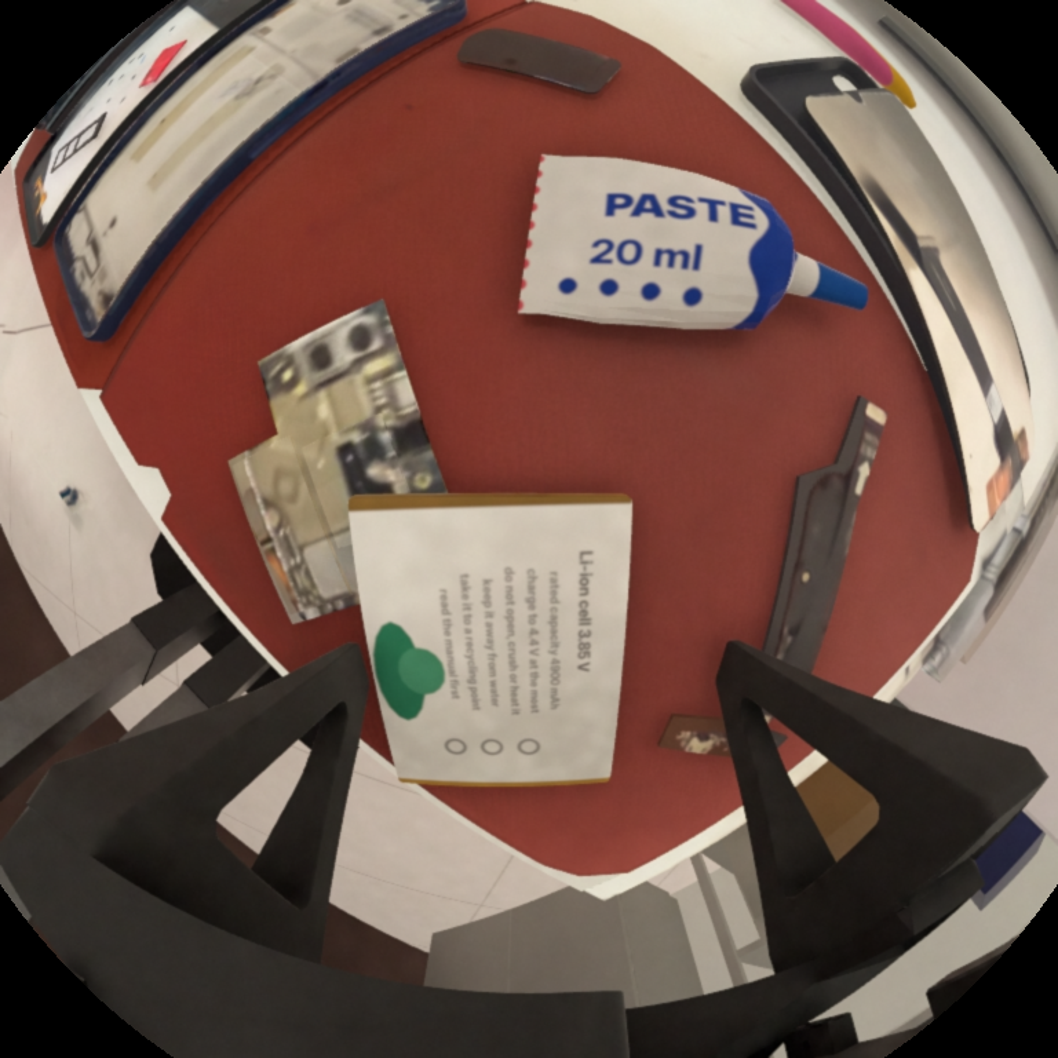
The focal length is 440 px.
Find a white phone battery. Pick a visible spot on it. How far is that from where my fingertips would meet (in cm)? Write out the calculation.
Where the fingertips would meet: at (545, 669), depth ≈ 10.0 cm
White phone battery: at (498, 598), depth ≈ 9.8 cm
Forward = object depth − fingertip depth = 9.8 − 10.0 = -0.2 cm
Right of the fingertips ≈ -1.1 cm
Down from the fingertips ≈ -1.7 cm
Straight-line distance = √(forward² + right² + down²) = √((-0.2)² + (-1.1)² + (-1.7)²) = 2.0 cm
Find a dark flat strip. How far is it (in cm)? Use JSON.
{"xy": [532, 64], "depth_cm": 7.2}
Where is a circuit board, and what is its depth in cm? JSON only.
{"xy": [331, 420], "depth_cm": 9.4}
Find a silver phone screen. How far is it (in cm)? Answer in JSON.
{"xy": [960, 287], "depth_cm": 7.6}
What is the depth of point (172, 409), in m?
0.094
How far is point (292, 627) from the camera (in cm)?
10.8
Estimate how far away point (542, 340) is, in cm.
9.3
